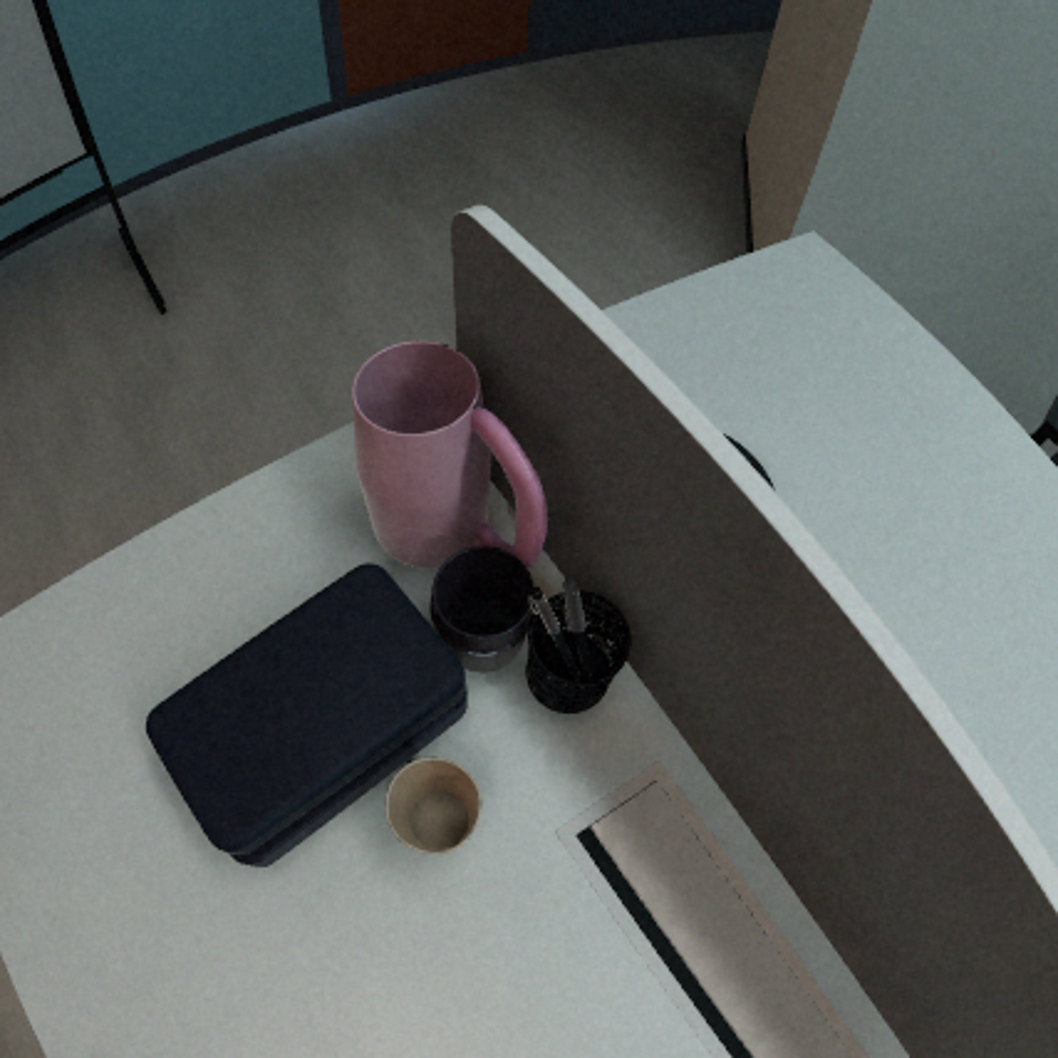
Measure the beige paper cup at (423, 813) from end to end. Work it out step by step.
Real size ≈ 7.9 cm
Endpoints: (398, 839), (468, 770)
Size in pixels = √((468 - 398)² + (839 - 770)²) = 98 px
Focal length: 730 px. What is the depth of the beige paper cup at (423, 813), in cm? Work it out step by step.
Distance from the camera = focal length × real size / size in pixels = 730 × 7.9 / 98 = 58.8 cm
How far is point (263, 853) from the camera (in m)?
0.571
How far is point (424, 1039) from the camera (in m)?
0.541
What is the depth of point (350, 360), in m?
1.852
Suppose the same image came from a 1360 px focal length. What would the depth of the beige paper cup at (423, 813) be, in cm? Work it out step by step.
Distance from the camera = focal length × real size / size in pixels = 1360 × 7.9 / 98 = 109.6 cm
